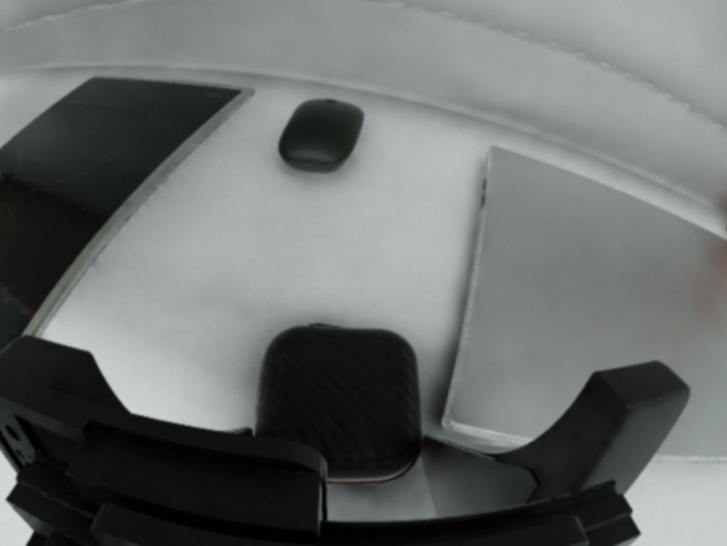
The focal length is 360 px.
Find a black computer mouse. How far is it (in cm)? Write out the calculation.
Position in the image: (329, 145)
Endpoints: (286, 124), (355, 147)
Apparent size = sqrt((355 - 286)^2 + (147 - 124)^2) = 73 px
Actual size: about 5.8 cm
Depth = focal length * actual size / apparent size = 360 * 5.8 / 73 = 28.6 cm
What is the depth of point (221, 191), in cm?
26.0
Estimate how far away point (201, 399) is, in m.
0.16
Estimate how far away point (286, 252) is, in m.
0.23
